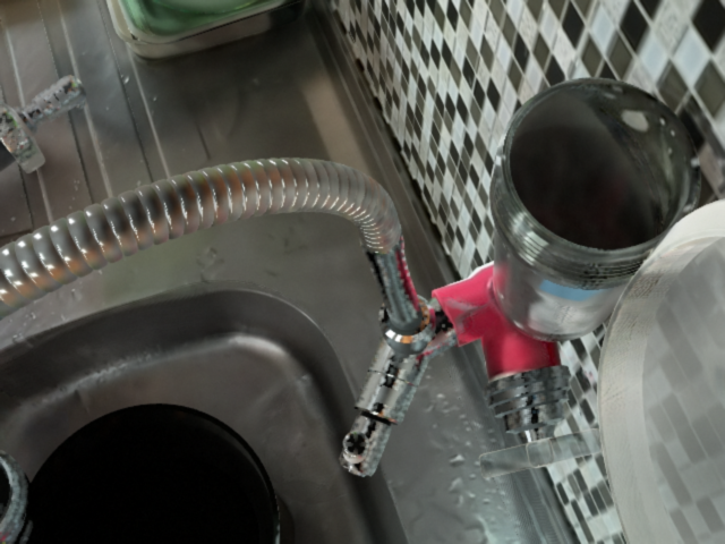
Tell me how far it is between the silver tap fitting @ (360, 442) and pixel (360, 185). Report lengths in centimetres. 14.2
Say the depth of pixel (480, 292). Report lengths in centimetres. 39.4
i need the depth for the translucent knob @ (548, 450)
Report lengths in centimetres. 35.6
What's the length of the vector from pixel (280, 365) to the translucent knob @ (548, 450)? Report lengths in centimetres. 46.1
Which object has the greater depth, pixel (45, 494) or the silver tap fitting @ (360, 442)? pixel (45, 494)
Could you estimate how far pixel (327, 341) is from the camera? Report lengths in centimetres. 71.1
